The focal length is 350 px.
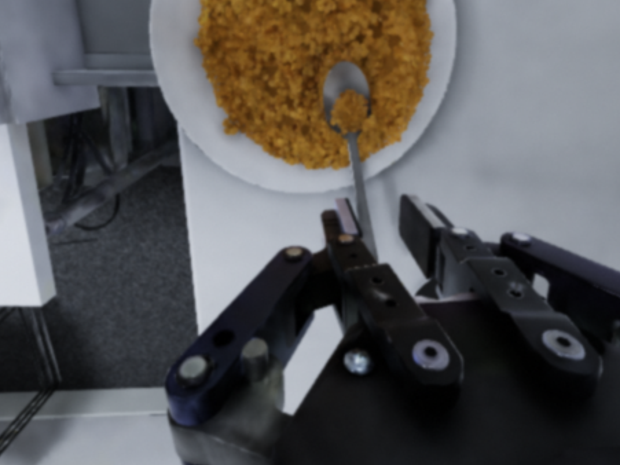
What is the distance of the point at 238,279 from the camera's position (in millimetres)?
295

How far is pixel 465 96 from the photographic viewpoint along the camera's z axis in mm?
234

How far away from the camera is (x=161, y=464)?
1.336 meters

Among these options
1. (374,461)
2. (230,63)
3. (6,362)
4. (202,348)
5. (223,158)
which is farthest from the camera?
(6,362)

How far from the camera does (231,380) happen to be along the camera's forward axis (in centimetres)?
8.2

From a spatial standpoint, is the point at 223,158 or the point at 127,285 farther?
the point at 127,285

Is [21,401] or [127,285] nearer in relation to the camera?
[127,285]

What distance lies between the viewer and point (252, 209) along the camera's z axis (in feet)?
0.876

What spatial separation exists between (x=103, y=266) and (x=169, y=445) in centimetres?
67.1

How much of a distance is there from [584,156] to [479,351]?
263 mm

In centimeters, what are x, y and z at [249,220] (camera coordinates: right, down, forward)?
(-4.7, -1.4, 27.1)

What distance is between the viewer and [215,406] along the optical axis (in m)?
0.078

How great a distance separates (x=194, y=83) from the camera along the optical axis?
0.700 ft

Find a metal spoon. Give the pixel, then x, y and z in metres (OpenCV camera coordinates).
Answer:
(356, 81), at (0.030, -0.100, 0.212)

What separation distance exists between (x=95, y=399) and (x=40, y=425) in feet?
0.581

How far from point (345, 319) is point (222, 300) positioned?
0.211 meters

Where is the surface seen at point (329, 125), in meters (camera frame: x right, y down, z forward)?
(0.013, -0.075, 0.226)

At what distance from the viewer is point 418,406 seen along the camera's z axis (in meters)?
0.068
